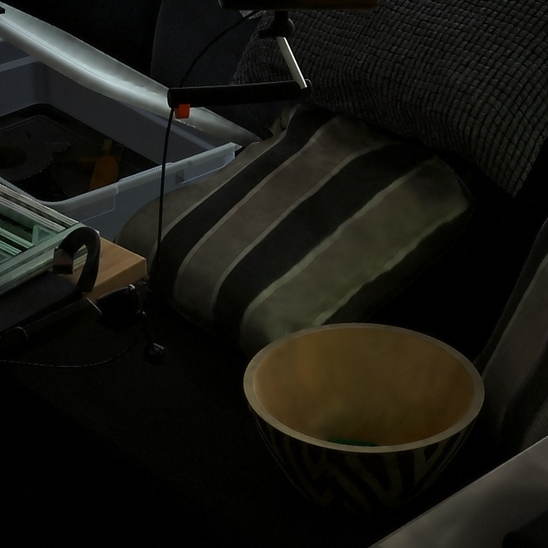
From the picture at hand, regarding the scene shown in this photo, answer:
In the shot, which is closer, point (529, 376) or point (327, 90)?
point (529, 376)

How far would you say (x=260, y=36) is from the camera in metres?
2.412

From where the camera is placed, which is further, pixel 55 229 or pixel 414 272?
pixel 414 272

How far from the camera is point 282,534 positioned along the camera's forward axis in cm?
281.5

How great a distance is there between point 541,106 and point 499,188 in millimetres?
258

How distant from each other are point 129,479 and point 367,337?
37.5 cm

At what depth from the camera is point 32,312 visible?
2697 mm

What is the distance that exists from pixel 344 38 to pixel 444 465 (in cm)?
67.7

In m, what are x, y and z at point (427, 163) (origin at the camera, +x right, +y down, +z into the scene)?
(0.222, -0.160, 3.170)

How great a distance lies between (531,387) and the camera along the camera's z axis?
2.812m

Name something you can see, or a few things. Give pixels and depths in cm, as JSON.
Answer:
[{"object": "white plastic lid", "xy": [66, 46], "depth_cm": 362.2}, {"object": "wooden handle", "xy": [102, 169], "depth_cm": 356.9}, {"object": "bowl", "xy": [365, 383], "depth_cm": 296.9}]

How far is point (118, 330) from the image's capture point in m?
2.848

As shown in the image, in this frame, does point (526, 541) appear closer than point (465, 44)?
Yes

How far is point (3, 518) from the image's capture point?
3227 millimetres

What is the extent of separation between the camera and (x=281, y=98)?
7.864 feet

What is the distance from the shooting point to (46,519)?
330.3 cm

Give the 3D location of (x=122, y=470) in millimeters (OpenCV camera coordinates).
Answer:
(-205, 266, 2968)

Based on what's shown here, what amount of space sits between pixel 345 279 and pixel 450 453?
0.396m
